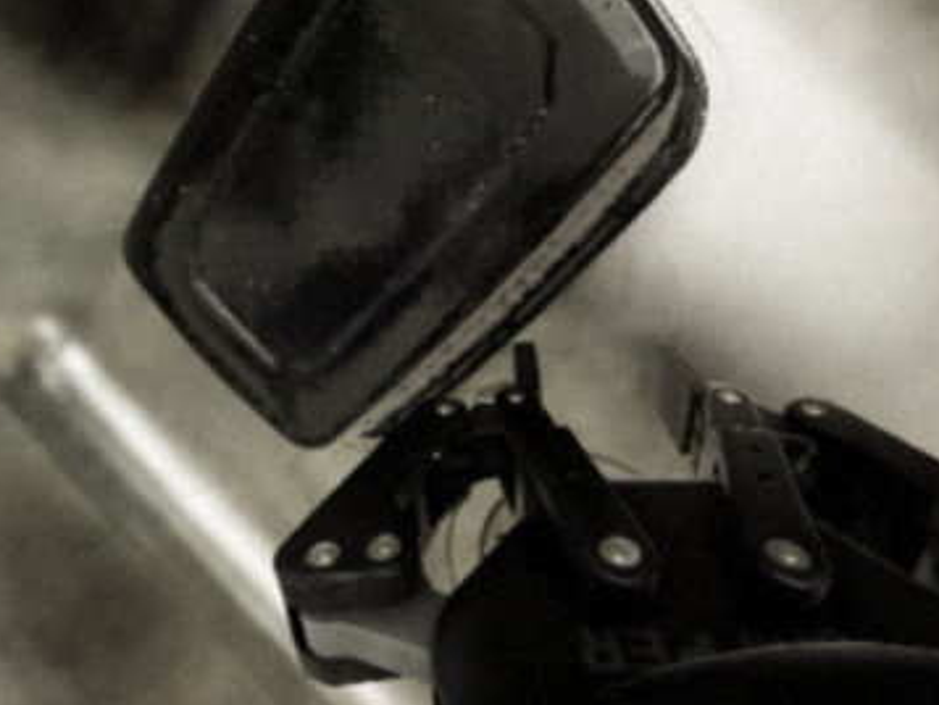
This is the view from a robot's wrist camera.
<question>Left or right: where is the surface at x=800, y=203 relative to the jaws?</question>
<answer>right</answer>
<question>Left or right: where is the black plastic takeaway tray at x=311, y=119 relative to the jaws?</question>
<answer>left</answer>
<question>Left or right: where is the surface at x=816, y=93 relative to the jaws?</question>
<answer>right</answer>
<question>wrist cam says up or down from the gripper's centerline for the black plastic takeaway tray?</question>
<answer>up</answer>
<question>Along the line the hand is pointing, how far ahead of the fingertips does the surface at x=816, y=93 lie?</question>
<answer>0.8 inches</answer>
<question>With 1.1 inches more along my pointing direction, would I still be short of the surface at x=800, y=203?</question>
<answer>no</answer>
